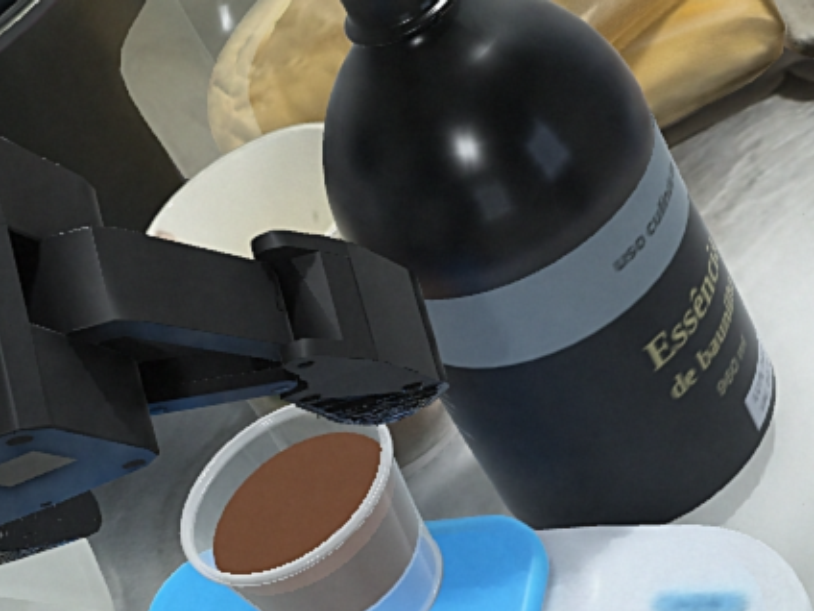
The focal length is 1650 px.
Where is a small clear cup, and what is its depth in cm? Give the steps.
Pixel: (285, 535)
Edge pixels: (224, 447), (431, 605)
Span in the image = sqrt((431 - 224)^2 + (605 - 447)^2) = 260 px
True span ≈ 7.5 cm
Distance from the camera = focal length * true span / span in the image = 1650 * 7.5 / 260 = 47.6 cm
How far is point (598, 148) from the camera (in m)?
0.419
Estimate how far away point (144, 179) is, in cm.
64.0
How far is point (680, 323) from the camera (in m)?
0.456
